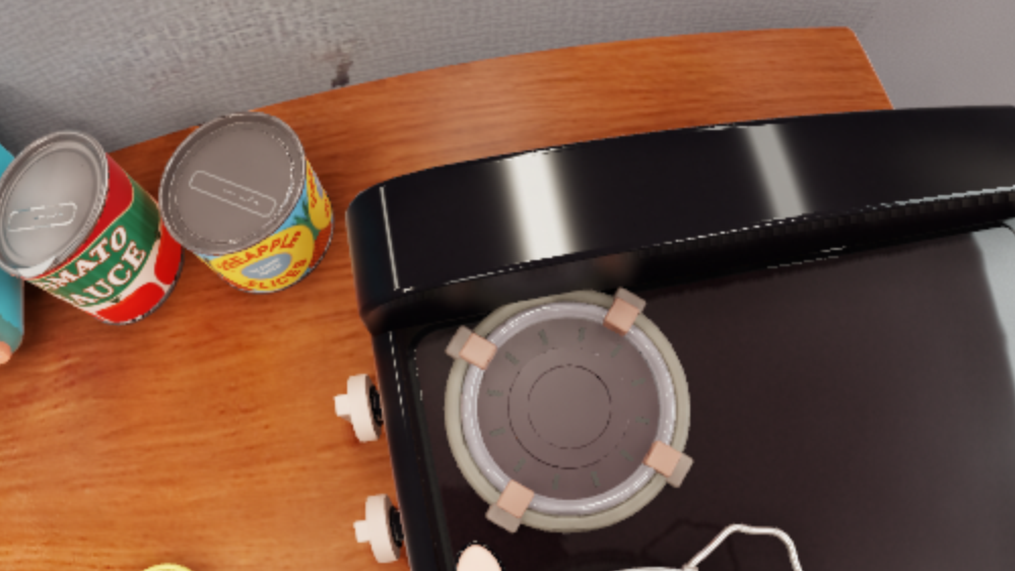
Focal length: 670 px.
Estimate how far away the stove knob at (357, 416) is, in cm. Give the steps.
True size ≈ 2.6 cm
Endpoints: (350, 376), (362, 440)
Apparent size = sqrt((362 - 350)^2 + (440 - 376)^2) = 65 px
Depth = focal length * true size / apparent size = 670 * 2.6 / 65 = 26.8 cm
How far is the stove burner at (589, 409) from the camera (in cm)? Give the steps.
True size ≈ 8.7 cm
Endpoints: (447, 436), (688, 391)
Apparent size = sqrt((688 - 447)^2 + (436 - 391)^2) = 245 px
Depth = focal length * true size / apparent size = 670 * 8.7 / 245 = 23.8 cm
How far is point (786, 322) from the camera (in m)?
0.241
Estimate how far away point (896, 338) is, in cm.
23.8
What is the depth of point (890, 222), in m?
0.227
